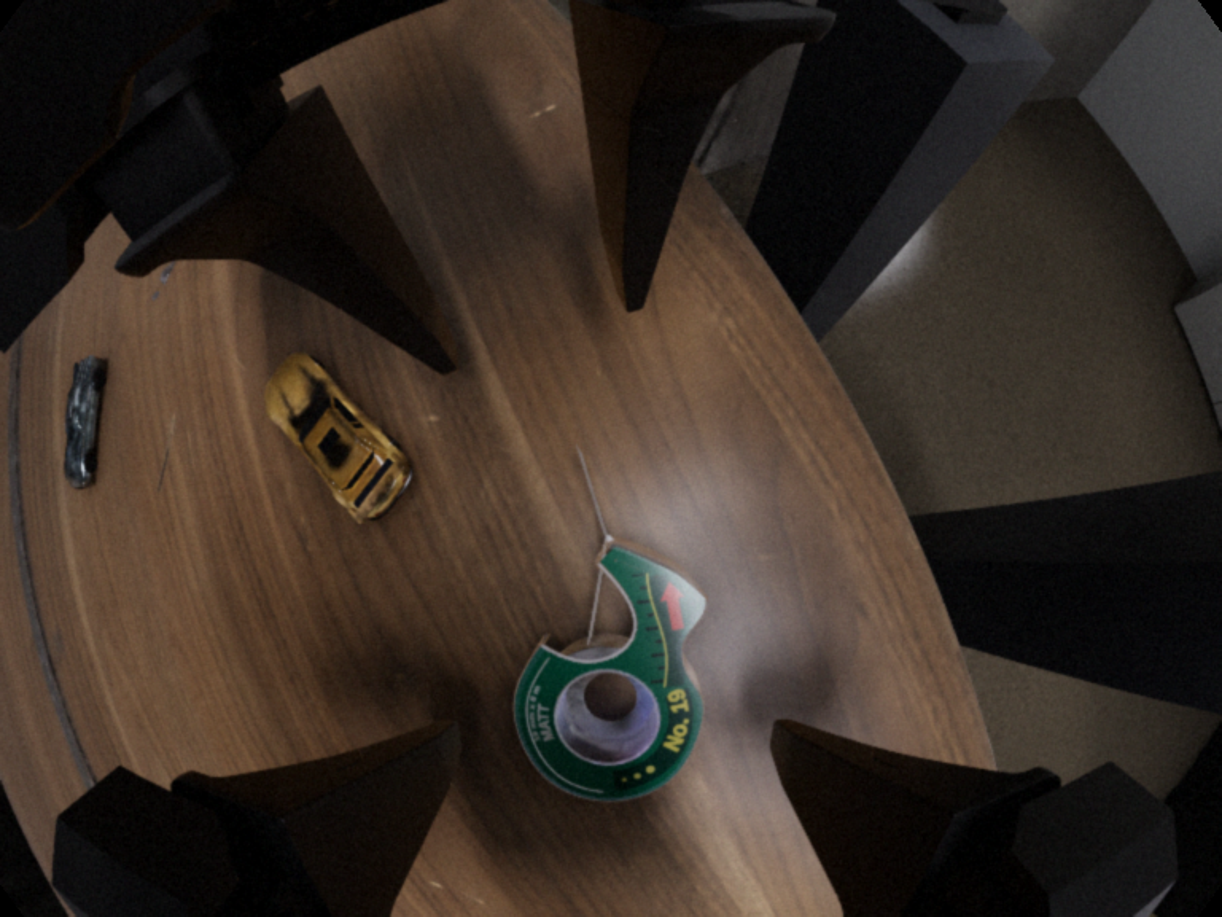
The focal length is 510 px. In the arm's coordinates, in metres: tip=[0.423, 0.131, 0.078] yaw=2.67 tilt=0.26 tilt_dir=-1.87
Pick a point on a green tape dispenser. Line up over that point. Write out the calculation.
Green tape dispenser: pixel (643, 734)
Where the gripper would land: (619, 701)
Error right in the image ~ 0.007 m
Error up in the image ~ -0.008 m
Image right, in the arm's axes = (cos(yaw), sin(yaw)) = (cos(2.67), sin(2.67)) = (-0.891, 0.454)
Image up, in the arm's axes = (-sin(yaw), cos(yaw)) = (-0.454, -0.891)
Move = error right * image right + error up * image up = 0.007 * (-0.891, 0.454) + (-0.008) * (-0.454, -0.891) = (-0.003, 0.010) m
Goal = tip + move = (0.423, 0.131) + (-0.003, 0.010) = (0.420, 0.141) m
Length of the move = sqrt((-0.003)**2 + 0.010**2) = 0.010 m
Lined up already (within 0.02 m)? 0.010 < 0.02, so yes
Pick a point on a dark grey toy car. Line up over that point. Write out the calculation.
Dark grey toy car: pixel (83, 417)
Where the gripper would land: (619, 701)
Error right in the image ~ -0.291 m
Error up in the image ~ 0.104 m
Image right, in the arm's axes = (cos(yaw), sin(yaw)) = (cos(2.67), sin(2.67)) = (-0.891, 0.454)
Image up, in the arm's axes = (-sin(yaw), cos(yaw)) = (-0.454, -0.891)
Move = error right * image right + error up * image up = -0.291 * (-0.891, 0.454) + 0.104 * (-0.454, -0.891) = (0.212, -0.225) m
Goal = tip + move = (0.423, 0.131) + (0.212, -0.225) = (0.635, -0.094) m
Length of the move = sqrt(0.212**2 + (-0.225)**2) = 0.309 m
Lined up already (within 0.02 m)? 0.309 >= 0.02, so no
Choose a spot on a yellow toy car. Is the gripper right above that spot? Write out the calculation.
Yellow toy car: pixel (379, 462)
Where the gripper would land: (619, 701)
Error right in the image ~ -0.080 m
Error up in the image ~ 0.079 m
Image right, in the arm's axes = (cos(yaw), sin(yaw)) = (cos(2.67), sin(2.67)) = (-0.891, 0.454)
Image up, in the arm's axes = (-sin(yaw), cos(yaw)) = (-0.454, -0.891)
Move = error right * image right + error up * image up = -0.080 * (-0.891, 0.454) + 0.079 * (-0.454, -0.891) = (0.035, -0.107) m
Goal = tip + move = (0.423, 0.131) + (0.035, -0.107) = (0.458, 0.024) m
Length of the move = sqrt(0.035**2 + (-0.107)**2) = 0.113 m
Lined up (within 0.02 m)? 0.113 >= 0.02, so no
